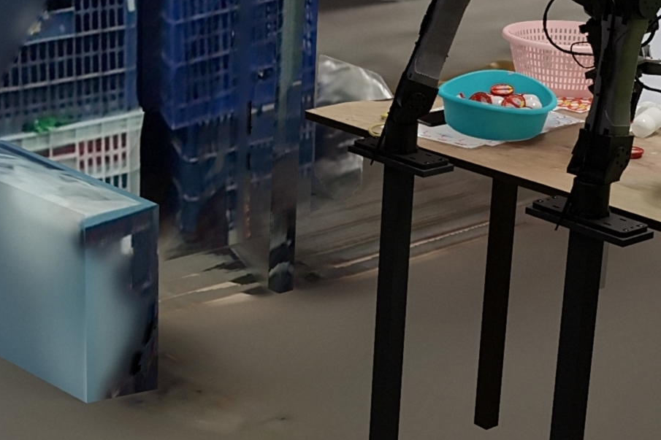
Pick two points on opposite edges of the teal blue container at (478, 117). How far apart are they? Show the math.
Actual span ≈ 22.6 cm
Opposite edges: (443, 105), (556, 105)
Span in pixels = 556 − 443 = 113 px
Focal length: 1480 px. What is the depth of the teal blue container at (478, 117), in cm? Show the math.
Distance = focal length × actual span ÷ span in pixels = 1480 × 22.6 ÷ 113 = 296.0 cm
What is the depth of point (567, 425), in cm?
257.3
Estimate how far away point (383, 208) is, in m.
2.854
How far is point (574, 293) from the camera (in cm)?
251.0
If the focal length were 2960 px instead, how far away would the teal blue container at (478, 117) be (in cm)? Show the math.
Distance = focal length × actual span ÷ span in pixels = 2960 × 22.6 ÷ 113 = 592.0 cm
